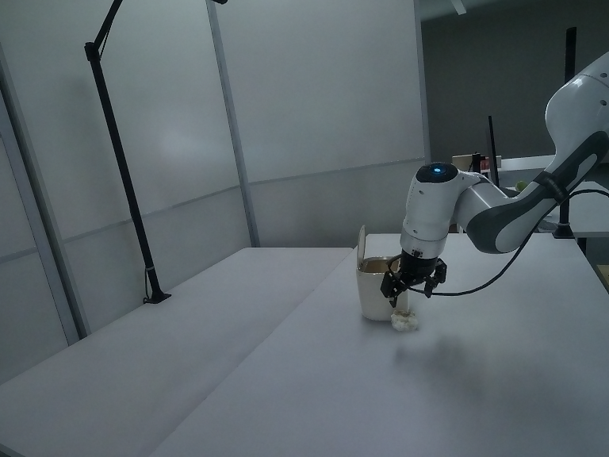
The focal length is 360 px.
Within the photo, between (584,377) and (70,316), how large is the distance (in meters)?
1.322

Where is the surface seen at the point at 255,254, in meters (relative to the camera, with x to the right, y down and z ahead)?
(-0.232, 0.123, 1.716)

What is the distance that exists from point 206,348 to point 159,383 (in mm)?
147

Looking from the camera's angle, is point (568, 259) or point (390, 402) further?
point (568, 259)

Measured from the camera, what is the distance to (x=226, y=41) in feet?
5.783

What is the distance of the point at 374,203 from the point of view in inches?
77.45

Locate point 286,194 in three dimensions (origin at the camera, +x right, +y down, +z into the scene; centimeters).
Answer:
(-9.6, -18.2, 195.0)

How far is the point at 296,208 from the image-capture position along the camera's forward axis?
6.460ft

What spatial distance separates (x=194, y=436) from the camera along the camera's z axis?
2.172ft

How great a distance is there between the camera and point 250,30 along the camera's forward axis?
175.2 cm

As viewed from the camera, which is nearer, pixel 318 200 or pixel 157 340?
pixel 157 340

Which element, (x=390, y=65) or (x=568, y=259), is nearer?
(x=568, y=259)

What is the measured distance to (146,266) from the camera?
130.4cm

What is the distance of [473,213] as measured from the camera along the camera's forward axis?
63.6 centimetres

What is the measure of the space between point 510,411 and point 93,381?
0.918m

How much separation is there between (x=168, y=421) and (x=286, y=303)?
504 millimetres

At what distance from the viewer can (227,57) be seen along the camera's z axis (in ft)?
5.840

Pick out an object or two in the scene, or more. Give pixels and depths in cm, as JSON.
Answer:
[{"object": "monitor", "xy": [492, 142], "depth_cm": 164.2}]
